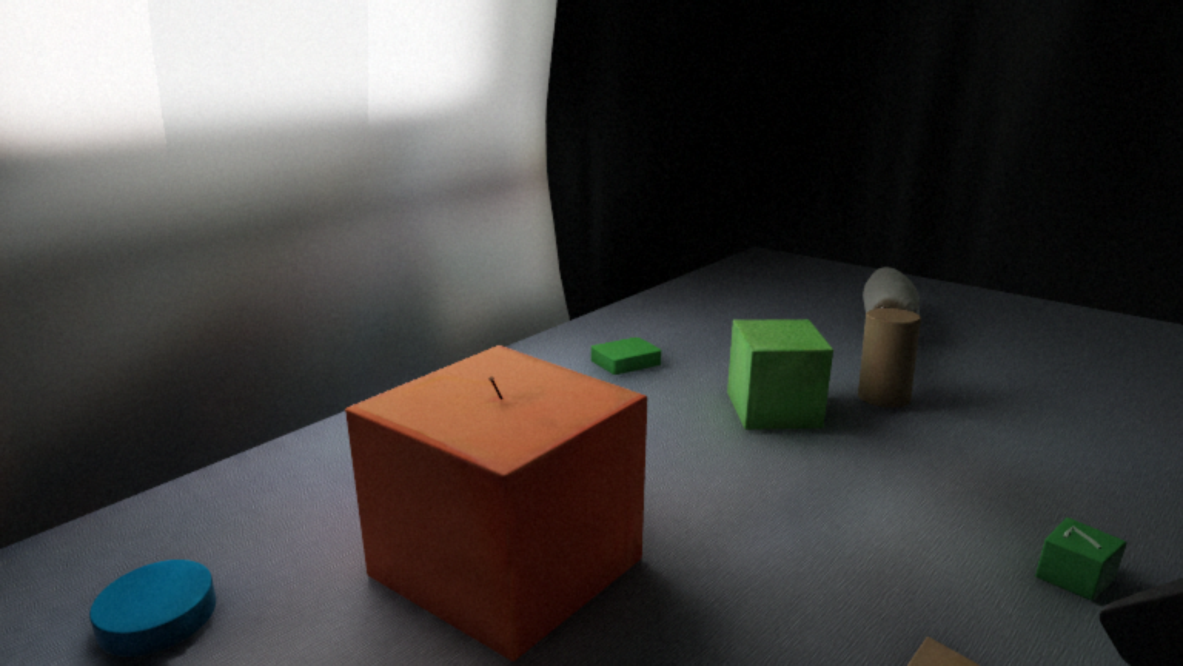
grip width for the small green cube at x=1082, y=555 - 3.9 cm.
the blue round disc camera distance - 34.1 cm.
the orange cube block at x=484, y=472 physical width - 14.1 cm.
the small green cube at x=1082, y=555 range from camera - 36.8 cm.
measured depth of the green textured block at x=778, y=358 - 51.0 cm.
which farther the wooden mallet vs the orange cube block at x=484, y=472 - The wooden mallet.
